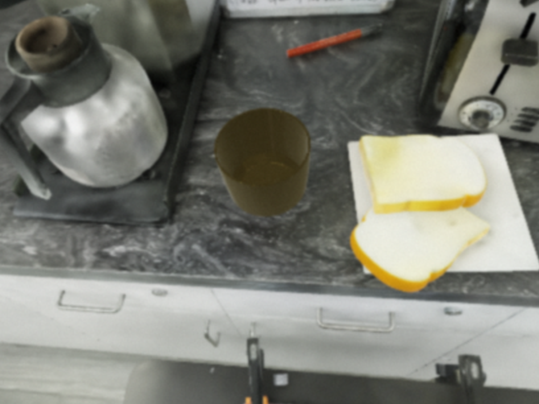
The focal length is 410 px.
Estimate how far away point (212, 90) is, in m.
0.623
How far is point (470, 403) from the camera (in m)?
0.465
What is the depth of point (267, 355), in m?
1.008
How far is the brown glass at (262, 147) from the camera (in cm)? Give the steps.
Real span: about 12.7 cm
Edge pixels: (262, 108), (262, 216)
Span in pixels = 216 - 108 = 108 px
Distance = focal length * real span / span in pixels = 410 * 12.7 / 108 = 48.2 cm
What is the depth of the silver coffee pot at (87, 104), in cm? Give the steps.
Real span: about 18.2 cm
Edge pixels: (5, 152), (138, 63)
Span in pixels = sqrt((138 - 5)^2 + (152 - 63)^2) = 160 px
Distance = focal length * real span / span in pixels = 410 * 18.2 / 160 = 46.6 cm
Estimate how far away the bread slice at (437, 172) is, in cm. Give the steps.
Real span: about 13.5 cm
Edge pixels: (364, 175), (484, 171)
Span in pixels = sqrt((484 - 364)^2 + (175 - 171)^2) = 120 px
Distance = focal length * real span / span in pixels = 410 * 13.5 / 120 = 46.1 cm
